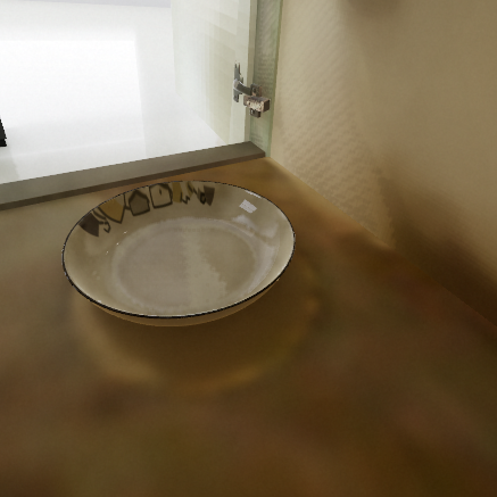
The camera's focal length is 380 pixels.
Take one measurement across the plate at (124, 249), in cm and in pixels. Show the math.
True span ≈ 19.7 cm
Edge pixels: (61, 253), (293, 253)
Apparent span = 293 - 61 = 232 px
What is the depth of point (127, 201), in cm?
39.7
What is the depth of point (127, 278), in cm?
34.0
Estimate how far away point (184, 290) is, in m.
0.335
